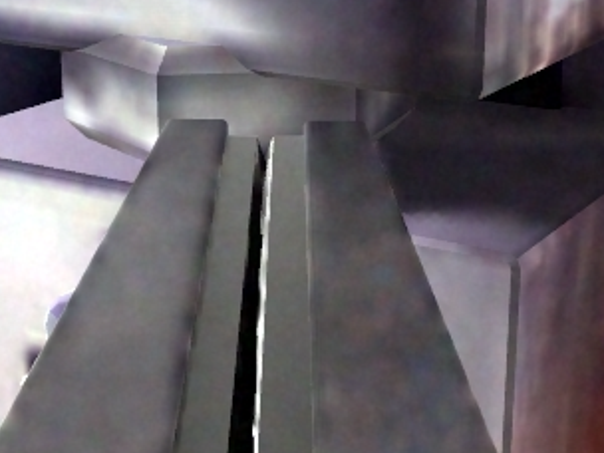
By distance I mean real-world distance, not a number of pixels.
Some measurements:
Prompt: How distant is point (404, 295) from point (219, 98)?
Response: 6.2cm

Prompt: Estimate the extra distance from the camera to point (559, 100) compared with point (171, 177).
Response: 8.6cm

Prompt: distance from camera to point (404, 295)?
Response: 6.1cm

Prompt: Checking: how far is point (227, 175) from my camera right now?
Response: 8.0cm

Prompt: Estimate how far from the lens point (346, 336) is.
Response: 5.7cm

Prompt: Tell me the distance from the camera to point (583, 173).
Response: 13.8cm

